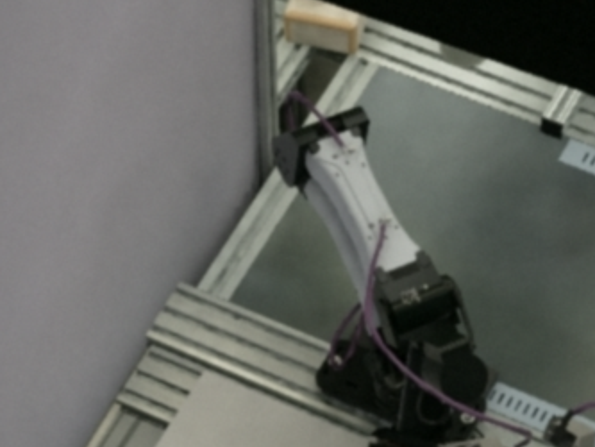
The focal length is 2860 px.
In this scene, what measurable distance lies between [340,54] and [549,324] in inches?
20.17

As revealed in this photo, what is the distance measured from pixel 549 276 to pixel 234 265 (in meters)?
0.389

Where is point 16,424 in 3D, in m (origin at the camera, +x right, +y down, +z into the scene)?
(-0.311, 0.223, 3.162)

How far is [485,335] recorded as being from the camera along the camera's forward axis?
136.37 inches

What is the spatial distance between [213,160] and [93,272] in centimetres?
31.3

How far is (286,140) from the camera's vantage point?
10.762 ft

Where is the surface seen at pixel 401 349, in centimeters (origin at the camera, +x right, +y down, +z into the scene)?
(11.8, 14.4, 325.7)

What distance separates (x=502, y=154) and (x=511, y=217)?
0.099 meters

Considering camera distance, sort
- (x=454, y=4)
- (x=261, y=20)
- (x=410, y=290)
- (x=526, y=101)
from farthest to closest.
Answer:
(x=526, y=101) → (x=261, y=20) → (x=410, y=290) → (x=454, y=4)

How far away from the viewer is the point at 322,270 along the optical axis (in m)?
3.526

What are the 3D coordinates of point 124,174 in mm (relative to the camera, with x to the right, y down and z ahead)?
(-194, -55, 3188)

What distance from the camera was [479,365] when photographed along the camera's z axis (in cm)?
312.7

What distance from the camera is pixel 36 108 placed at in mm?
2872

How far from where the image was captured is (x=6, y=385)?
3085mm

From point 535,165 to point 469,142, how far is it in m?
0.091

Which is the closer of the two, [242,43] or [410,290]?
[410,290]

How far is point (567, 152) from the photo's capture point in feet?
11.898

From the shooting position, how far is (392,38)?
3.753 meters

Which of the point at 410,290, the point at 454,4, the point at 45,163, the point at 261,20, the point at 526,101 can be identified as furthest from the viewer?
the point at 526,101

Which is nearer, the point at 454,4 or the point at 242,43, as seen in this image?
the point at 454,4

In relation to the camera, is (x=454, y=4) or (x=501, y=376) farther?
(x=501, y=376)

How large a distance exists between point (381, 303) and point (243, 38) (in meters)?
0.414

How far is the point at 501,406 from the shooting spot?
3.402 m
